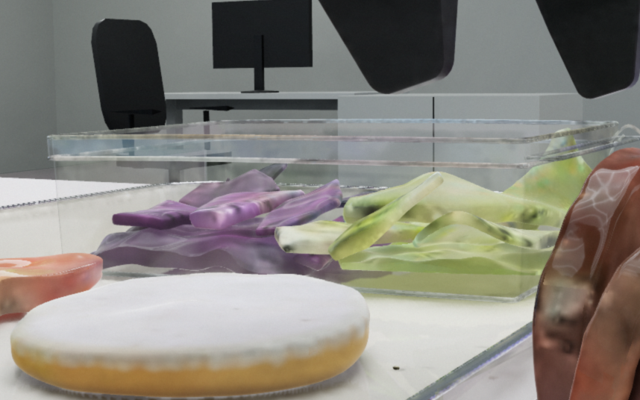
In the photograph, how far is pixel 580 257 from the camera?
0.561 feet

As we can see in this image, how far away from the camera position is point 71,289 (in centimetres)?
37.9

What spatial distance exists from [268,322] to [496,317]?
101mm

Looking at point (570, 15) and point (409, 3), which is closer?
point (409, 3)

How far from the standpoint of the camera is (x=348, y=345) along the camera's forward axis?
0.957 feet

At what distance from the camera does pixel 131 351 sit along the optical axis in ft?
0.91

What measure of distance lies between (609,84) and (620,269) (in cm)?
7.7

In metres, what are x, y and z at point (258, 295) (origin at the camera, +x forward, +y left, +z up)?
(0.330, 0.017, -0.026)

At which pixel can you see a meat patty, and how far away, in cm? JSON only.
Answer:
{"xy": [634, 322], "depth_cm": 16.1}

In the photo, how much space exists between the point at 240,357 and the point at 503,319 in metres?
0.12

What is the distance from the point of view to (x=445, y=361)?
314mm

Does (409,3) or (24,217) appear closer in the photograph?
(409,3)

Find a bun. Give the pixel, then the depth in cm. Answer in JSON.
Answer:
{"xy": [197, 319], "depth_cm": 29.8}

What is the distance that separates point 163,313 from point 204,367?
1.35 inches

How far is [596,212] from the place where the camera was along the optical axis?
0.17 m

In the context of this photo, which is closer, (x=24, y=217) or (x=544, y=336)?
(x=544, y=336)

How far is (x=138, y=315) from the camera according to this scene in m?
0.30

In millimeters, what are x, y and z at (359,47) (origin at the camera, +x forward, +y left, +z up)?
(163, -5, 20)

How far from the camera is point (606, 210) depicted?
6.91 inches
